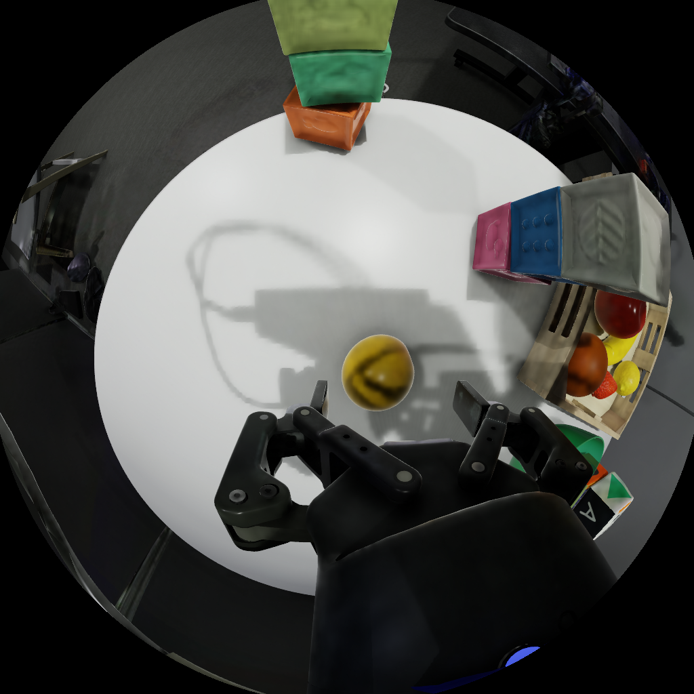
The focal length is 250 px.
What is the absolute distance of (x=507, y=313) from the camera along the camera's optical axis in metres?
0.210

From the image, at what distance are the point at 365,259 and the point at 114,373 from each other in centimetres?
35.0

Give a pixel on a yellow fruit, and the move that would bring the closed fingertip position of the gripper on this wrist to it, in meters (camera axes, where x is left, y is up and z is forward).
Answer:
(382, 377), offset (0.006, 0.005, 0.001)

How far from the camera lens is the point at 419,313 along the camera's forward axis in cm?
21.0

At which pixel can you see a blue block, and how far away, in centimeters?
(538, 239), 11.3 centimeters

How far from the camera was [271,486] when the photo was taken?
0.211ft

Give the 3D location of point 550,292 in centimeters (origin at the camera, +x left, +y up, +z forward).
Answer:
(-22.5, 6.0, 20.2)

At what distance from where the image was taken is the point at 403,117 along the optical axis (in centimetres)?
15.4

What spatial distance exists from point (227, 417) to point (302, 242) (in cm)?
19.7

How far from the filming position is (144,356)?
221mm

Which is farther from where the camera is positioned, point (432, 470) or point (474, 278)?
point (474, 278)

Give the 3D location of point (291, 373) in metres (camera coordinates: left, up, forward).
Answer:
(0.052, -0.025, 0.227)

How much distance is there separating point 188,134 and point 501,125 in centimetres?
148.4

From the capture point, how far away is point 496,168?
0.544 ft

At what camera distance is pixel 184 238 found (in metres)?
0.186

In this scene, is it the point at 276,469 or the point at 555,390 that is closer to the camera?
the point at 276,469

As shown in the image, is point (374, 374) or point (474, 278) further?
point (474, 278)

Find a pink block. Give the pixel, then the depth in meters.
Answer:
[495, 234], 0.160 meters

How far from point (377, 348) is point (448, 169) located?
17.7cm

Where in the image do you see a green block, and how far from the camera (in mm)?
(320, 81), 87 mm

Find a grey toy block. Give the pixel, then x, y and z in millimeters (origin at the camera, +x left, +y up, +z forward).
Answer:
(596, 236), at (-120, 53, 66)

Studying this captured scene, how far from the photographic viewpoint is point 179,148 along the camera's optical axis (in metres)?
0.701
